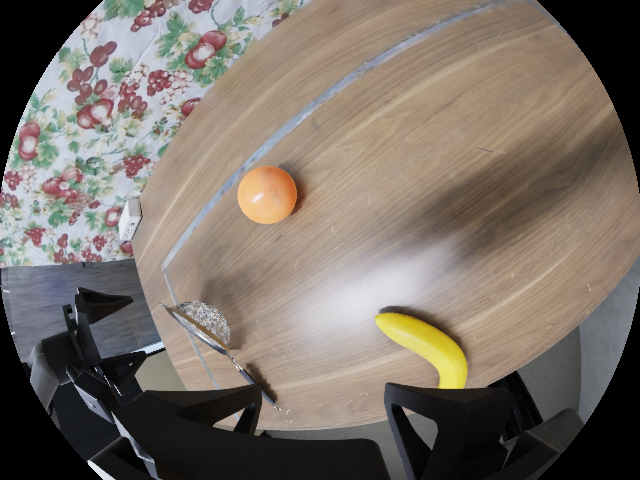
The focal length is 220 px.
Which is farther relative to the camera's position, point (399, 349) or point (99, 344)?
point (99, 344)

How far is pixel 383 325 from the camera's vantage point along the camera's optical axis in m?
0.23

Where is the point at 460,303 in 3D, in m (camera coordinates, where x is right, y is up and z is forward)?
(0.165, -0.075, 0.218)

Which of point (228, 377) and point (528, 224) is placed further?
point (228, 377)

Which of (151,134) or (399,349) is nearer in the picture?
(399,349)

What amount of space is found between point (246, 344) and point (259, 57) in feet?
1.81

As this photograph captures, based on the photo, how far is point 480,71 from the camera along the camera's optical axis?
182 mm

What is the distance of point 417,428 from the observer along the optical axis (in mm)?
1010

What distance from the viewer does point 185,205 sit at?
41.4 cm

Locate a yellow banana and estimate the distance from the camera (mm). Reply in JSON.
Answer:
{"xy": [447, 359], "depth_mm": 192}

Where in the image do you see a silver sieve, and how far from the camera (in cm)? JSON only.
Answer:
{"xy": [222, 339], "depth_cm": 30.9}

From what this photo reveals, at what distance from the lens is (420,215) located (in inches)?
9.29

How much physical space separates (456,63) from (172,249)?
0.65m

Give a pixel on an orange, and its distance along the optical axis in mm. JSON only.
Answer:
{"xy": [265, 201], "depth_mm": 242}

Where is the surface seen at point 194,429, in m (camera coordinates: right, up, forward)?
(-0.030, -0.046, 0.034)

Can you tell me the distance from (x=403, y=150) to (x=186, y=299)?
0.51 m

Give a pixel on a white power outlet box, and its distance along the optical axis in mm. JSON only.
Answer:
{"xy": [132, 210], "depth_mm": 499}

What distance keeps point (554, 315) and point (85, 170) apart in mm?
929

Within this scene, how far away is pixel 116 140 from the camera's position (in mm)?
323

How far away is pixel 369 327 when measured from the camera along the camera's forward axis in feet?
0.87

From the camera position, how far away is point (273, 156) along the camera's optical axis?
314mm
